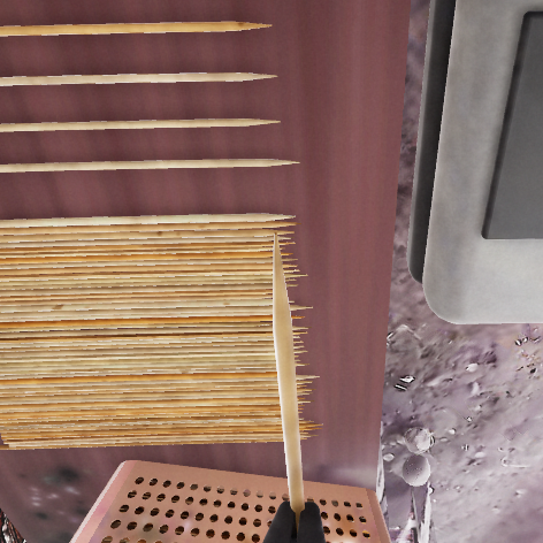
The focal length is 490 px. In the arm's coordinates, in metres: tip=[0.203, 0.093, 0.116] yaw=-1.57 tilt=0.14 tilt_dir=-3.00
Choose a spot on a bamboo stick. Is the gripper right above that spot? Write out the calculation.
Bamboo stick: at (115, 331)
Going straight down, the gripper lands at: (317, 167)
Offset right in the image ≈ -0.127 m
Offset up in the image ≈ -0.109 m
Image right, in the arm's axes = (cos(yaw), sin(yaw)) = (cos(-1.57), sin(-1.57)) = (0.001, -1.000)
Image up, in the arm's axes = (-sin(yaw), cos(yaw)) = (1.000, 0.001)
Move = offset right × image right + offset up × image up = -0.127 × (0.001, -1.000) + (-0.109) × (1.000, 0.001) = (-0.109, 0.127) m
New position = tip + move = (0.203, 0.093) + (-0.109, 0.127) = (0.094, 0.220) m
Distance to move = √((-0.109)² + 0.127²) = 0.167 m
Lined up (within 0.02 m)? 0.167 ≥ 0.02, so no
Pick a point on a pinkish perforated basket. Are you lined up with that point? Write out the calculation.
Pinkish perforated basket: at (85, 542)
Going straight down, the gripper lands at: (317, 167)
Offset right in the image ≈ -0.158 m
Offset up in the image ≈ -0.241 m
Image right, in the arm's axes = (cos(yaw), sin(yaw)) = (cos(-1.57), sin(-1.57)) = (0.001, -1.000)
Image up, in the arm's axes = (-sin(yaw), cos(yaw)) = (1.000, 0.001)
Move = offset right × image right + offset up × image up = -0.158 × (0.001, -1.000) + (-0.241) × (1.000, 0.001) = (-0.241, 0.158) m
New position = tip + move = (0.203, 0.093) + (-0.241, 0.158) = (-0.038, 0.251) m
Distance to move = √((-0.241)² + 0.158²) = 0.288 m
Lined up (within 0.02 m)? 0.288 ≥ 0.02, so no
